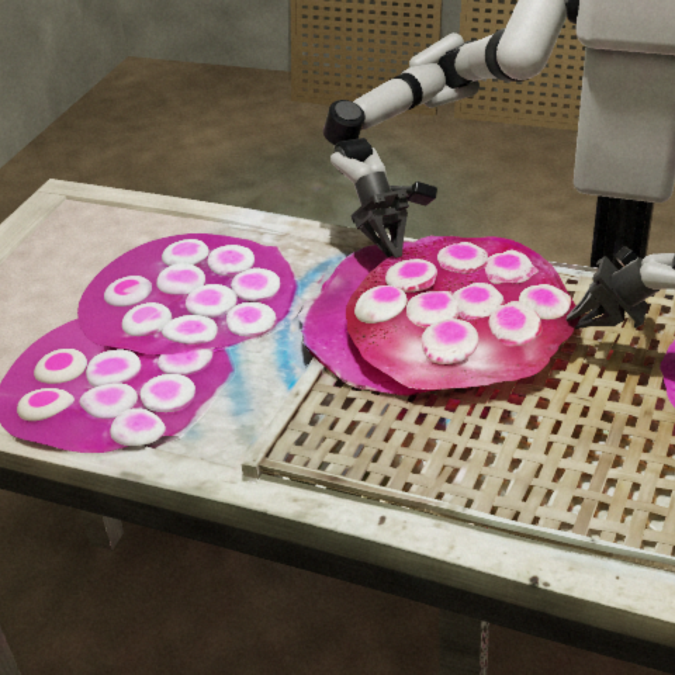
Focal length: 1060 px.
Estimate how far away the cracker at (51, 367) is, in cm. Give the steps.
Physical size ≈ 8.3 cm
Opposite edges: (33, 372), (85, 360)
Apparent size = √((85 - 33)² + (372 - 360)²) = 53 px
Depth = focal length · physical size / apparent size = 1060 · 8.3 / 53 = 166.0 cm
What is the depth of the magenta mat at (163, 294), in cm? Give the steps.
Physical size ≈ 38.3 cm
Opposite edges: (78, 305), (298, 279)
Apparent size = √((298 - 78)² + (305 - 279)²) = 222 px
Depth = focal length · physical size / apparent size = 1060 · 38.3 / 222 = 182.9 cm
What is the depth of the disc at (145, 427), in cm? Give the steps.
Physical size ≈ 7.8 cm
Opposite edges: (111, 427), (164, 427)
Apparent size = 164 - 111 = 53 px
Depth = focal length · physical size / apparent size = 1060 · 7.8 / 53 = 156.0 cm
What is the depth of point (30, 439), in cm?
155.3
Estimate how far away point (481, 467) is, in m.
1.461
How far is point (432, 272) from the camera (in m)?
1.695
